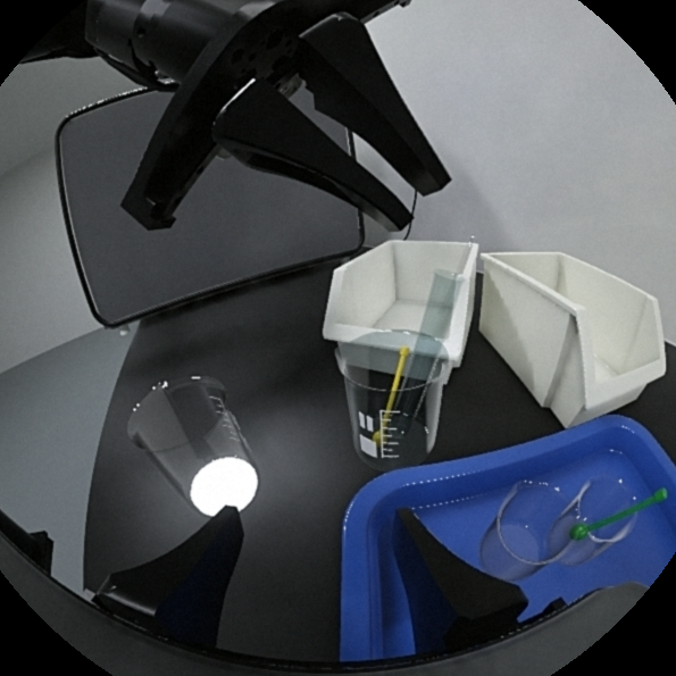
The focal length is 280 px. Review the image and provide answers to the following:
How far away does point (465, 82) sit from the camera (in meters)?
0.41

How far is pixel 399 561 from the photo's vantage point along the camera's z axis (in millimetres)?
95

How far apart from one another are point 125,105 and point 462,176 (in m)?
0.81

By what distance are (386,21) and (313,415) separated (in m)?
1.03

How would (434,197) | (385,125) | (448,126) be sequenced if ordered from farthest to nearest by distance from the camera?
1. (434,197)
2. (448,126)
3. (385,125)

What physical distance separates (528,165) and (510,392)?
46.7cm

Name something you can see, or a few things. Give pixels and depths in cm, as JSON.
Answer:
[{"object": "clear beaker", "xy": [190, 423], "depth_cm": 21.2}, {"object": "small clear container", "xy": [531, 507], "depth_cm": 13.0}, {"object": "white bin", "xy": [587, 341], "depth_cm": 16.9}]

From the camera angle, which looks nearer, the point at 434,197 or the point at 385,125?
the point at 385,125

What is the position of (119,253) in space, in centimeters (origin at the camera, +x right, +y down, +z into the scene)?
(-48.7, -18.4, 48.0)

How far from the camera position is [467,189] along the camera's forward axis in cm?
56.2

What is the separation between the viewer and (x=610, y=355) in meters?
0.24

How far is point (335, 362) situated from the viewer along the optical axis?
367 mm

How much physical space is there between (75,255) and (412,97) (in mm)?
928

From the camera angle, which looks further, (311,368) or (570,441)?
(311,368)

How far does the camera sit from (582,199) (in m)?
0.34

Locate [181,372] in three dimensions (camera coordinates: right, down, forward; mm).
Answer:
(-240, 54, 387)

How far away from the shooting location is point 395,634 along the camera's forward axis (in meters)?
0.10

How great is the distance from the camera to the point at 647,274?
26.7 centimetres
